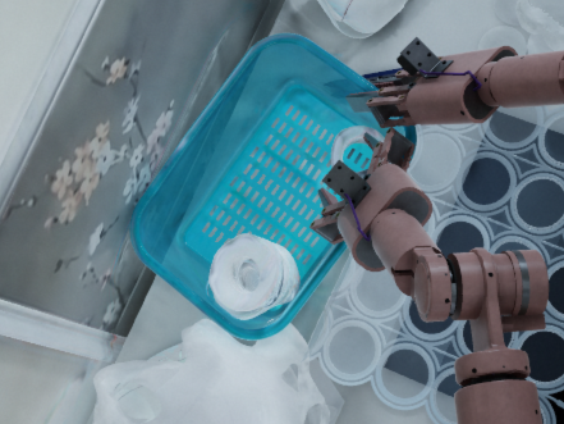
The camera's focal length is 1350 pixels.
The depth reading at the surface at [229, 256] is 1.40 meters.
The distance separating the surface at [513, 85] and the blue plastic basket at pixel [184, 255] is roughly 0.45 meters.
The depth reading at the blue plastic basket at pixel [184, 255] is 1.50 meters.
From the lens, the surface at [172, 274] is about 1.44 meters away.
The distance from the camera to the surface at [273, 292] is 1.38 meters.
